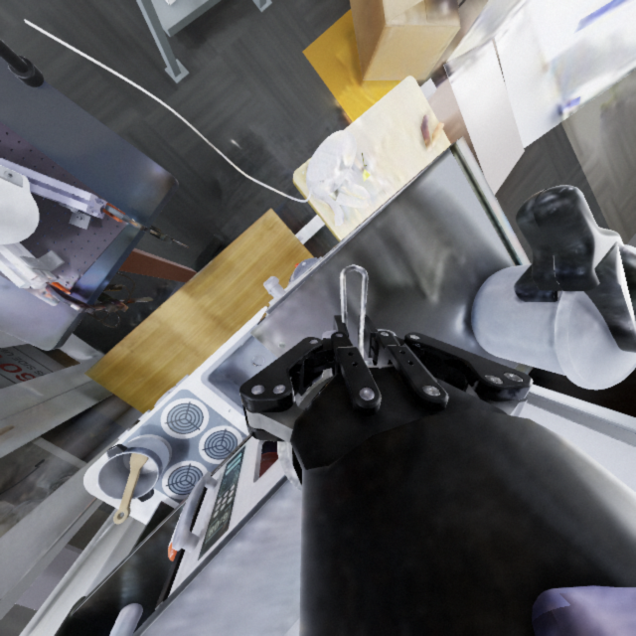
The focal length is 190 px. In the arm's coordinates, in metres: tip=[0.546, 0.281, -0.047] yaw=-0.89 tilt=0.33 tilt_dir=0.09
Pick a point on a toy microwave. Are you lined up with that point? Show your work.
Toy microwave: pixel (234, 484)
Going straight down, the gripper lands at: (336, 321)
Gap right in the picture ≈ -0.137 m
Gap up in the picture ≈ -0.245 m
Picture right, in the arm's axes = (cos(yaw), sin(yaw)) = (cos(-0.89), sin(-0.89)) = (0.629, -0.777)
Picture up, in the arm's axes = (-sin(yaw), cos(yaw)) = (0.777, 0.629)
Move = gap right * picture right + gap up * picture up = -0.137 * (0.629, -0.777) + (-0.245) * (0.777, 0.629) = (-0.277, -0.048) m
New position = tip + move = (0.546, 0.281) + (-0.277, -0.048) = (0.269, 0.233) m
Length of the move = sqrt((-0.277)^2 + (-0.048)^2) = 0.281 m
Lined up (within 0.02 m)? 0.281 >= 0.02, so no
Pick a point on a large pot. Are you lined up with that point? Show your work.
Large pot: pixel (525, 319)
Going straight down, the gripper lands at: (336, 321)
Gap right in the picture ≈ 0.174 m
Gap up in the picture ≈ 0.000 m
Picture right, in the arm's axes = (cos(yaw), sin(yaw)) = (cos(-0.89), sin(-0.89)) = (0.629, -0.777)
Picture up, in the arm's axes = (-sin(yaw), cos(yaw)) = (0.777, 0.629)
Move = gap right * picture right + gap up * picture up = 0.174 * (0.629, -0.777) + 0.000 * (0.777, 0.629) = (0.109, -0.135) m
New position = tip + move = (0.546, 0.281) + (0.109, -0.135) = (0.655, 0.146) m
Length of the move = sqrt(0.109^2 + (-0.135)^2) = 0.174 m
Lined up (within 0.02 m)? 0.174 >= 0.02, so no
